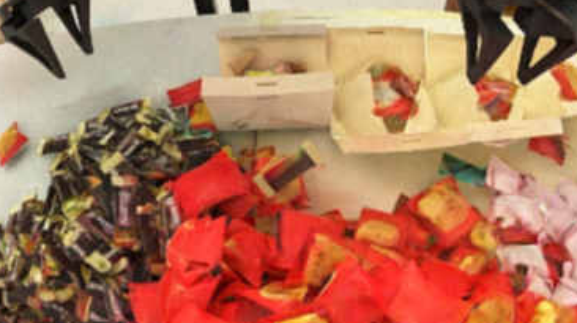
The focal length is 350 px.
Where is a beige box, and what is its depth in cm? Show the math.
Pixel: (241, 106)
Endpoints: (202, 79), (333, 75)
Apparent span = √((333 − 202)² + (79 − 75)²) = 131 px
Physical span ≈ 12.6 cm
Distance from the camera = focal length × physical span ÷ apparent span = 350 × 12.6 ÷ 131 = 33.7 cm
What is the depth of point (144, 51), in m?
0.484
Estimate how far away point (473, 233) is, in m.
0.304
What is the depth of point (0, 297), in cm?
22.0
